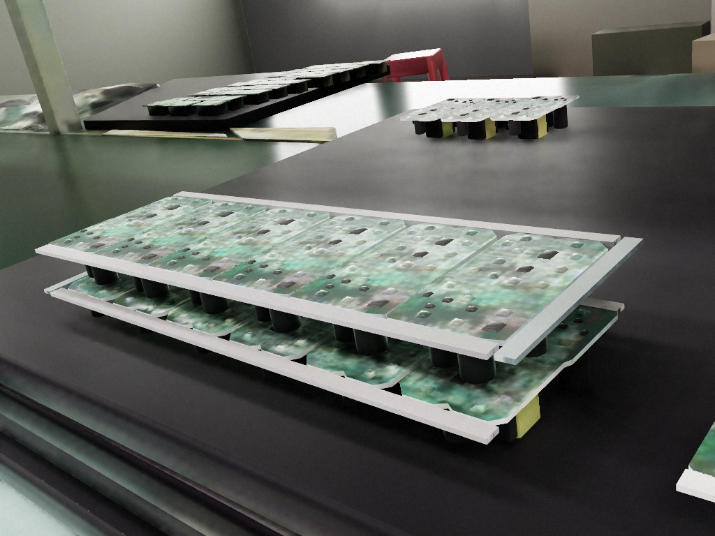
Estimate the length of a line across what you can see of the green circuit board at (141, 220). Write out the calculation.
Physical size ≈ 5.2 cm
Edge pixels: (69, 249), (199, 198)
Apparent size = sqrt((199 - 69)^2 + (249 - 198)^2) = 140 px
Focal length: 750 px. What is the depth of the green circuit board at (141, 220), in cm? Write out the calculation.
Depth = focal length * physical size / apparent size = 750 * 5.2 / 140 = 27.9 cm
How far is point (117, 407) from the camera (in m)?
0.211
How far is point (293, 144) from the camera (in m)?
0.805
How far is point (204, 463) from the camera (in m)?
0.186
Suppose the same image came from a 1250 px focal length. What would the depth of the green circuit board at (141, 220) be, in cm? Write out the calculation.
Depth = focal length * physical size / apparent size = 1250 * 5.2 / 140 = 46.4 cm
